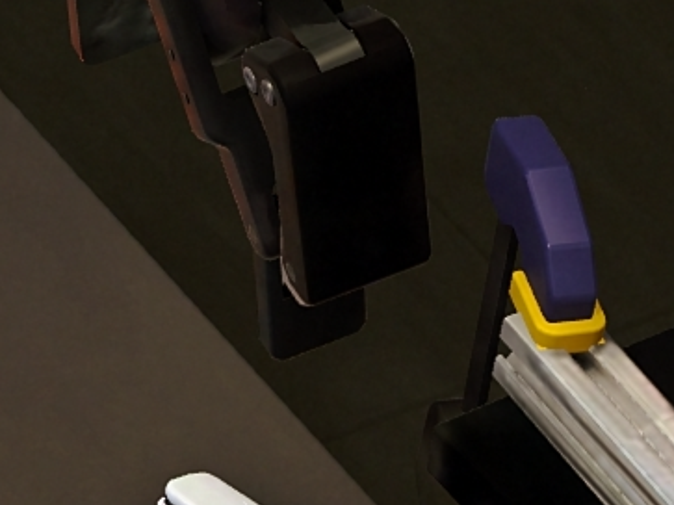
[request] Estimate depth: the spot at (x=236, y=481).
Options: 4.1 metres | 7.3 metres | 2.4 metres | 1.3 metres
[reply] 1.3 metres
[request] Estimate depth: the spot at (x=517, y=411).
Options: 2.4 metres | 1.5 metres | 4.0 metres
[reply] 1.5 metres
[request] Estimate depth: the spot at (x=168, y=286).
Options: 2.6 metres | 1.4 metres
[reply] 1.4 metres
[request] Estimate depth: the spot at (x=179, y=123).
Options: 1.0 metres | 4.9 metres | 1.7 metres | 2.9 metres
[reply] 2.9 metres
